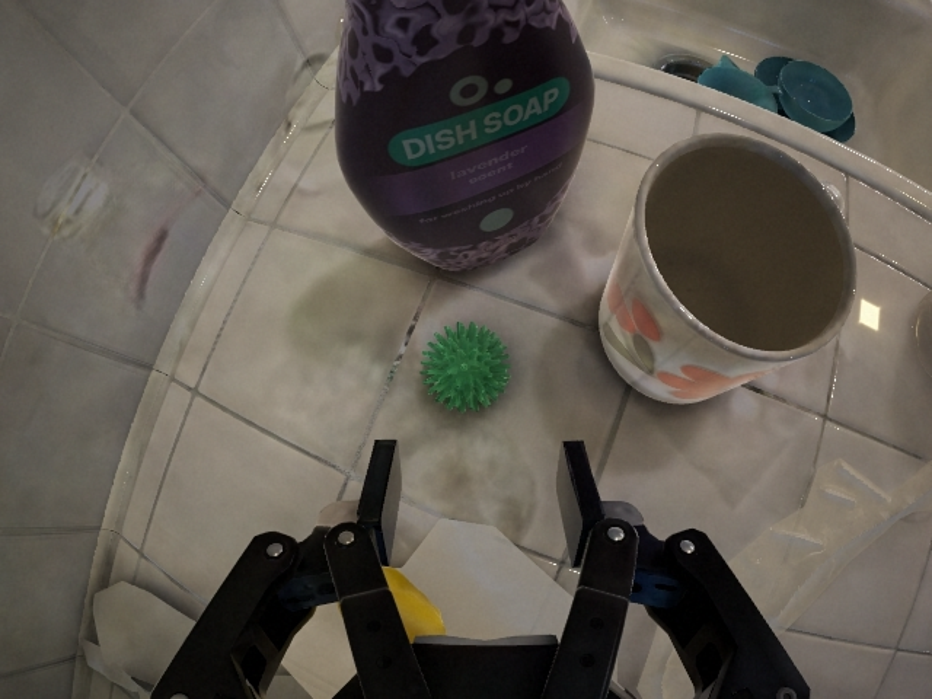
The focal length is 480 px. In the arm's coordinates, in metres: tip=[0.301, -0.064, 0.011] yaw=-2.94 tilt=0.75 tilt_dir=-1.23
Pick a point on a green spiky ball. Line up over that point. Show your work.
Green spiky ball: at (481, 356)
Where the gripper would land: (492, 458)
Gap right in the picture ≈ -0.002 m
Gap up in the picture ≈ 0.042 m
Picture right, in the arm's axes = (cos(yaw), sin(yaw)) = (cos(-2.94), sin(-2.94)) = (-0.980, -0.200)
Picture up, in the arm's axes = (-sin(yaw), cos(yaw)) = (0.200, -0.980)
Move = gap right × picture right + gap up × picture up = -0.002 × (-0.980, -0.200) + 0.042 × (0.200, -0.980) = (0.010, -0.041) m
Target = tip + move = (0.301, -0.064) + (0.010, -0.041) = (0.311, -0.105) m
Distance to move = √(0.010² + (-0.041)²) = 0.042 m
Lined up to begin with (within 0.02 m)? 0.042 ≥ 0.02, so no
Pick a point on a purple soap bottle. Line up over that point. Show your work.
Purple soap bottle: at (500, 99)
Where the gripper would land: (492, 458)
Gap right in the picture ≈ 0.013 m
Gap up in the picture ≈ 0.105 m
Picture right, in the arm's axes = (cos(yaw), sin(yaw)) = (cos(-2.94), sin(-2.94)) = (-0.980, -0.200)
Picture up, in the arm's axes = (-sin(yaw), cos(yaw)) = (0.200, -0.980)
Move = gap right × picture right + gap up × picture up = 0.013 × (-0.980, -0.200) + 0.105 × (0.200, -0.980) = (0.008, -0.105) m
Target = tip + move = (0.301, -0.064) + (0.008, -0.105) = (0.309, -0.169) m
Distance to move = √(0.008² + (-0.105)²) = 0.105 m
Lined up to begin with (within 0.02 m)? 0.105 ≥ 0.02, so no
